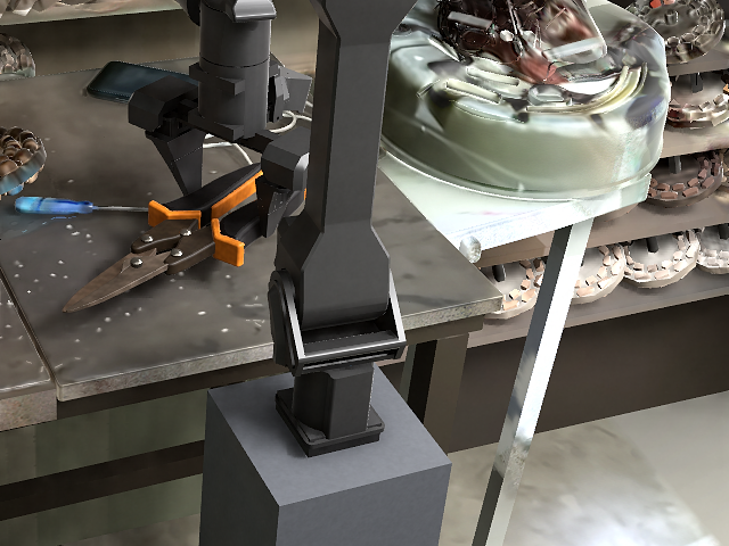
So how far is the spot at pixel (299,178) from the blue handled screwdriver seen at (49,206)?
A. 0.15 m
B. 0.26 m
C. 0.45 m
D. 0.09 m
B
whats closer to the camera the spot at pixel (509,280) or the blue handled screwdriver seen at (49,206)
A. the spot at pixel (509,280)
B. the blue handled screwdriver seen at (49,206)
B
How much greater is the camera distance to the spot at pixel (532,225) than to the spot at pixel (95,378)?
A. 0.09 m
B. 0.16 m
C. 0.31 m
D. 0.58 m
C
What is the distance between the camera and the spot at pixel (299,178)?
A. 2.51 m
B. 1.24 m
B
Which object lies further away from the lens, the spot at pixel (619,290) or the spot at pixel (100,167)?
A. the spot at pixel (619,290)
B. the spot at pixel (100,167)
A
